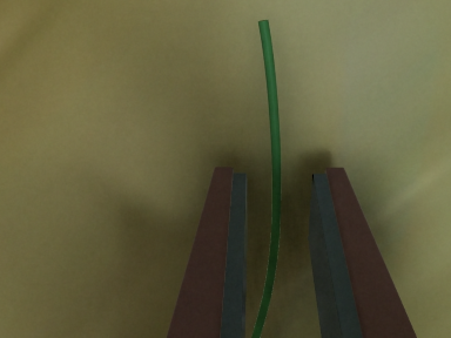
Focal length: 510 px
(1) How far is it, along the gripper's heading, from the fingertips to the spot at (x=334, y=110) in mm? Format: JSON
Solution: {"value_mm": 17}
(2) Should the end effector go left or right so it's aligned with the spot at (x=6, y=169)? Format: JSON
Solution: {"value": "left"}
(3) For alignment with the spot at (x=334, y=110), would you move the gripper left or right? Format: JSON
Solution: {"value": "right"}
